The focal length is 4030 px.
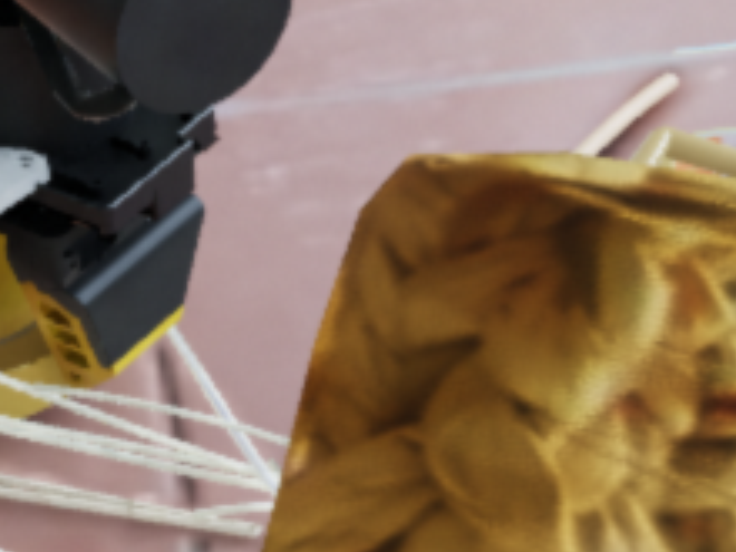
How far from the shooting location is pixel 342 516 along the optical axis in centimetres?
76.1

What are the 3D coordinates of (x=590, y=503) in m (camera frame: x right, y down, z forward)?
(0.042, 0.043, 0.764)

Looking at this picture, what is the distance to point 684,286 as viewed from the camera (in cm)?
81.3

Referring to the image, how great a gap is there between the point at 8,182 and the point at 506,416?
380 millimetres

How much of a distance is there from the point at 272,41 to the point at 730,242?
0.282 metres

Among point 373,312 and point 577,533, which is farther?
point 373,312

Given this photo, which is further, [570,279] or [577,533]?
[570,279]

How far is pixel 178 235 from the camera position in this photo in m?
1.195

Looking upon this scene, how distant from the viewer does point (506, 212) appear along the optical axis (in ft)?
2.729

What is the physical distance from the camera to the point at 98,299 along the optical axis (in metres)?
1.168

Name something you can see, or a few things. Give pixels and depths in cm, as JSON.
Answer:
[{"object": "pale thin strips", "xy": [98, 503], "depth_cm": 118.2}]

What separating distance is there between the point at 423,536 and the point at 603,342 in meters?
0.067

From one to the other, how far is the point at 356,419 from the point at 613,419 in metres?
0.050

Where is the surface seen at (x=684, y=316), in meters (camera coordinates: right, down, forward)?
(0.063, 0.008, 0.806)

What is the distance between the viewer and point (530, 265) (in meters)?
0.818

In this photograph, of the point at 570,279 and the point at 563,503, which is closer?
the point at 563,503

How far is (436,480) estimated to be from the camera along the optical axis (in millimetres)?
769

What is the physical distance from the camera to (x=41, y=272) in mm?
1159
